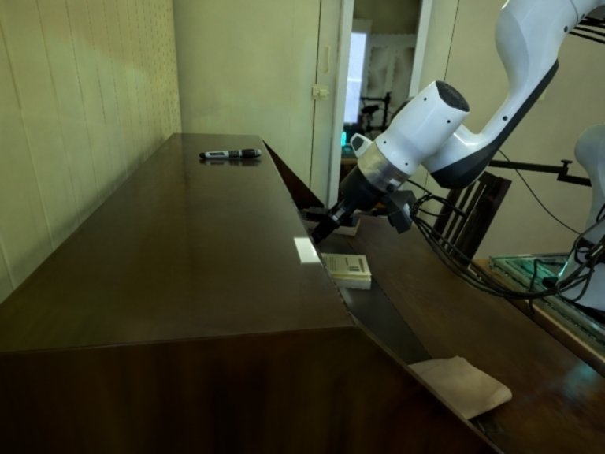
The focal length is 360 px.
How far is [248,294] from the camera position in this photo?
1.009ft

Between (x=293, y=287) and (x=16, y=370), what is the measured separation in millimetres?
202

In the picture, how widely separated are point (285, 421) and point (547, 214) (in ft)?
7.450

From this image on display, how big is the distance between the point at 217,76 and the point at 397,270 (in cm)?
109.7

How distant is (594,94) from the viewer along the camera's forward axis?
1.834 m

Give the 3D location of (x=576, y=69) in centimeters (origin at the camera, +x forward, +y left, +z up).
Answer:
(176.4, -132.9, 76.3)

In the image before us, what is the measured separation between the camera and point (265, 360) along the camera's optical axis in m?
0.271

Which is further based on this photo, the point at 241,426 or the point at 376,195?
the point at 376,195

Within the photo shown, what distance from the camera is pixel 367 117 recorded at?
164.2cm

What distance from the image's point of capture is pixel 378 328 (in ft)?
2.249

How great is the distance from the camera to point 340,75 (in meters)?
1.542

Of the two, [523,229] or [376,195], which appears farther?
[523,229]

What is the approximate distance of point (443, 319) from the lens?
74.4 cm

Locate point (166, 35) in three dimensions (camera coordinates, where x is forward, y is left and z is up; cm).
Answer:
(122.2, 45.7, 64.5)

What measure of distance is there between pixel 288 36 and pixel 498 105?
105.7 centimetres

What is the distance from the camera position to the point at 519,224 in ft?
6.734

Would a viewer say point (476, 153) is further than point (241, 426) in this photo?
Yes

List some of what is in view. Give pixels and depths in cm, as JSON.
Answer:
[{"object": "chair", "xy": [488, 208], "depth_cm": 131.0}]
